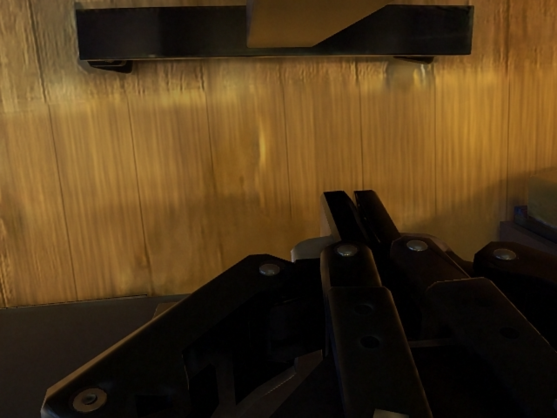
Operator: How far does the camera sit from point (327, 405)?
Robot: 0.086 m
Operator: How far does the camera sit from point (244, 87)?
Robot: 0.982 m
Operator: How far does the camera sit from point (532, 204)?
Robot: 0.978 m
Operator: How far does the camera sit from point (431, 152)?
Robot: 1.027 m
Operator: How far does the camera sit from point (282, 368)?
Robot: 0.123 m
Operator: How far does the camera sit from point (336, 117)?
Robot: 1.003 m
